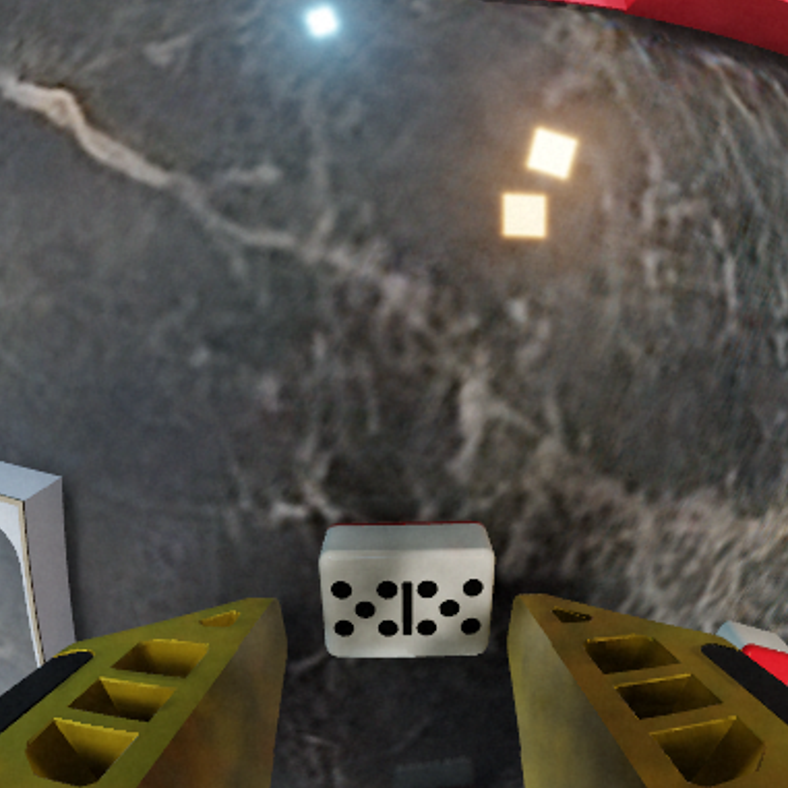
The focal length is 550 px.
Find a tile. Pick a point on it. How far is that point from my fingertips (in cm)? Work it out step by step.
Where the fingertips would meet: at (396, 622), depth ≈ 9.4 cm
Tile: at (387, 611), depth ≈ 8.9 cm
Forward = object depth − fingertip depth = 8.9 − 9.4 = -0.5 cm
Right of the fingertips ≈ -0.2 cm
Down from the fingertips ≈ -0.4 cm
Total distance = √(forward² + right² + down²) = √((-0.5)² + (-0.2)² + (-0.4)²) = 0.7 cm
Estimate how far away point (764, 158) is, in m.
0.078
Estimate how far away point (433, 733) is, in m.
0.113
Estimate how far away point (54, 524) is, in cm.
9.8
